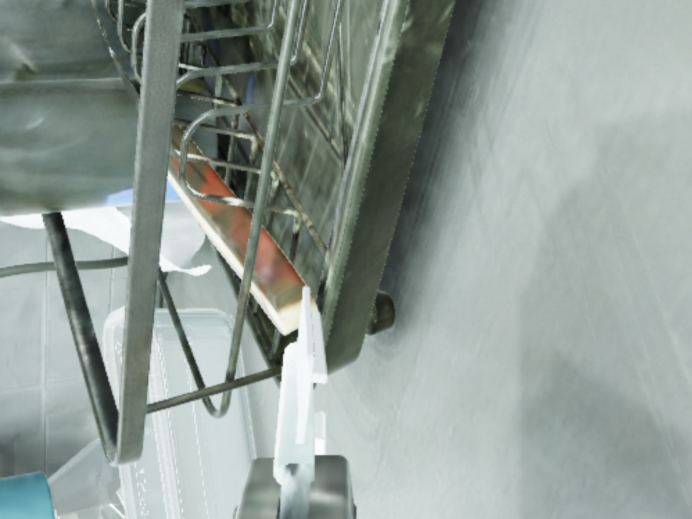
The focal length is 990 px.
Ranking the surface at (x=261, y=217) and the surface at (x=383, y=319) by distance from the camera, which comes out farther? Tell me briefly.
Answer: The surface at (x=383, y=319).
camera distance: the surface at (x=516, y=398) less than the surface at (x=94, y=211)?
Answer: yes
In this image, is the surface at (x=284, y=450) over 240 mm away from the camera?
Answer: no
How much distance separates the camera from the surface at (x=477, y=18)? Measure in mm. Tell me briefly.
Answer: Roughly 347 mm.
